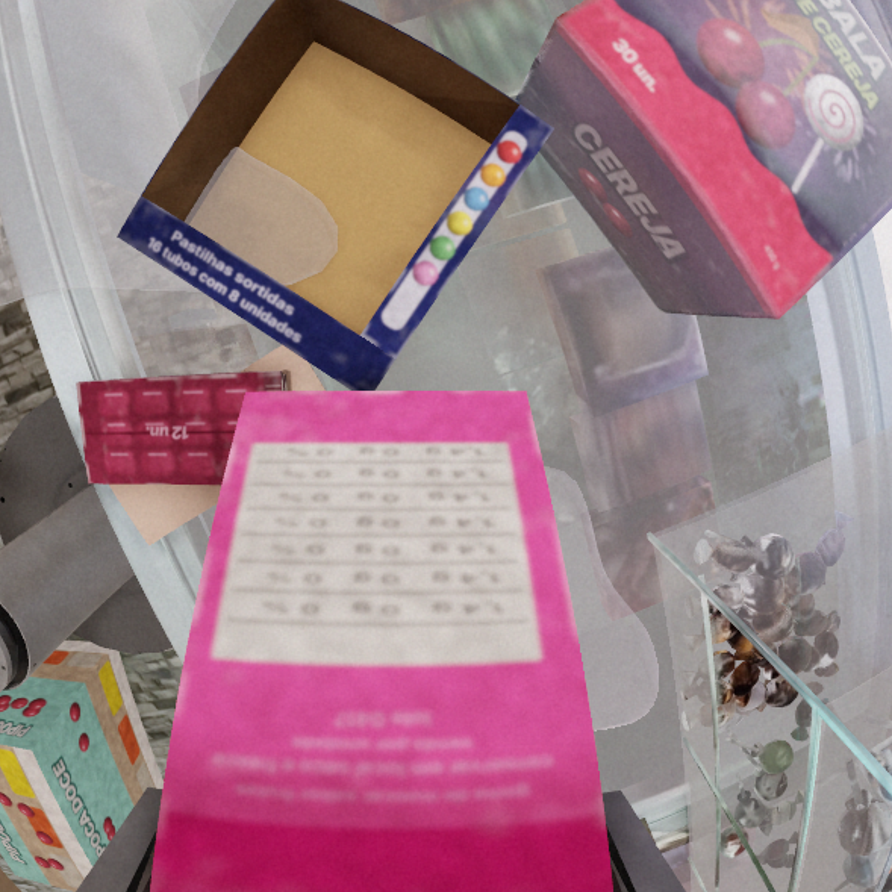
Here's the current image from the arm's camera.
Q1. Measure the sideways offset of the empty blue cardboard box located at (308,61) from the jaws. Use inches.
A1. Close to 1.5 inches left.

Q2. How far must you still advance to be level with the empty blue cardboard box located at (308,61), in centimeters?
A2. Around 19.6 centimeters to go.

